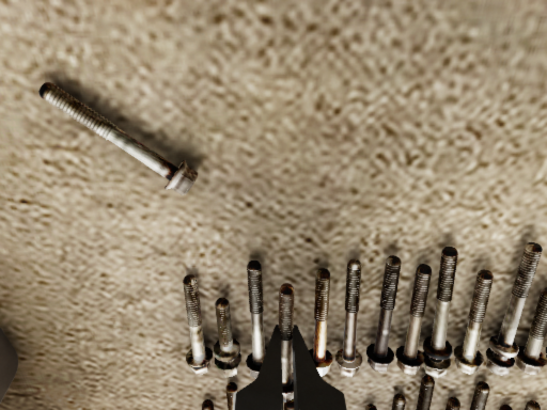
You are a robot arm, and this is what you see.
Operator: Looking at this photo, what's the depth of pixel x=428, y=381?
Robot: 15.9 cm
Operator: I want to know how far pixel x=348, y=347 is from the camera.
Robot: 14.7 cm
Operator: Estimate how far from the lens pixel x=350, y=321 is.
Robot: 14.2 cm
Operator: How much distance separates the camera from pixel x=421, y=361?
Robot: 14.8 cm
